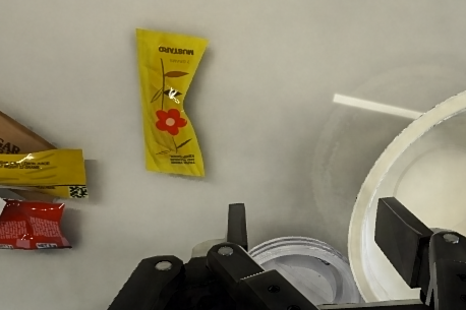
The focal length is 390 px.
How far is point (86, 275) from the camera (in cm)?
26.5
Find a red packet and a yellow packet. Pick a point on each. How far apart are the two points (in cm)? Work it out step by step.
Red packet: at (31, 219), depth ≈ 23.0 cm
Yellow packet: at (183, 55), depth ≈ 20.8 cm
Difference across the image ≈ 12.9 cm
Depth difference = 23.0 − 20.8 = 2.2 cm
Total distance = √(difference across the image² + depth difference²) = √(12.9² + 2.2²) = 13.1 cm
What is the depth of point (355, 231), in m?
0.20
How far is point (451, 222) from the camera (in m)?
0.27
